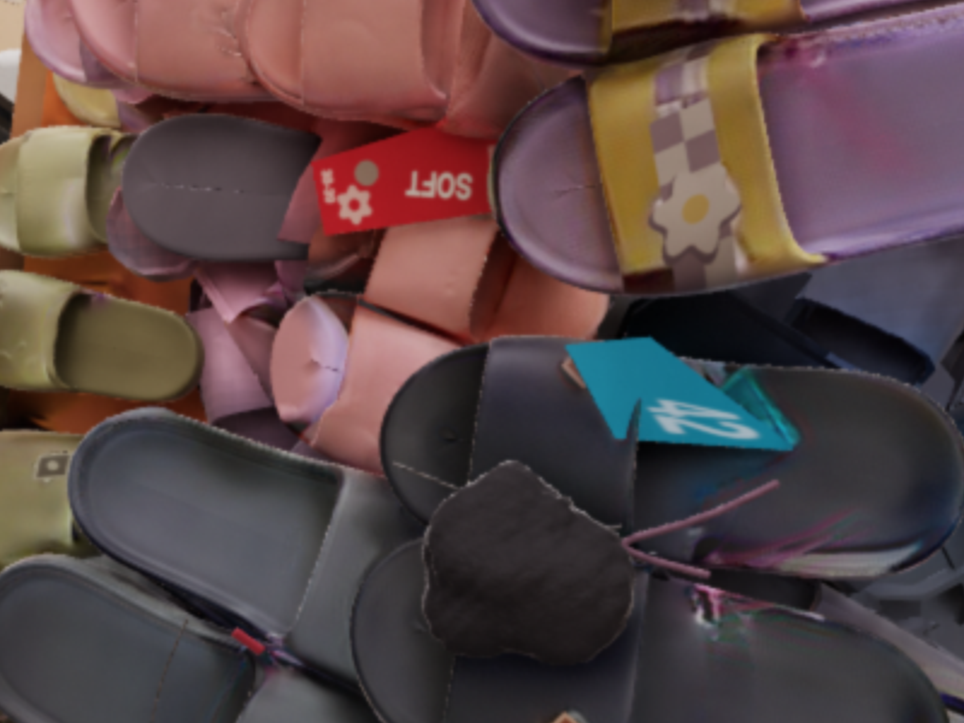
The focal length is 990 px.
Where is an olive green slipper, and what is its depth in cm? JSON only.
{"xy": [71, 328], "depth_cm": 75.9}
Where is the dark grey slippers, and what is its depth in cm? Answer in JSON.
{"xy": [169, 702], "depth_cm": 52.0}
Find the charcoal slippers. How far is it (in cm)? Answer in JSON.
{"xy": [782, 678], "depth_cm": 43.6}
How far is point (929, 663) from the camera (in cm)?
49.1
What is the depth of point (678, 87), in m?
0.400
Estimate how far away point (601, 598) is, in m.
0.404
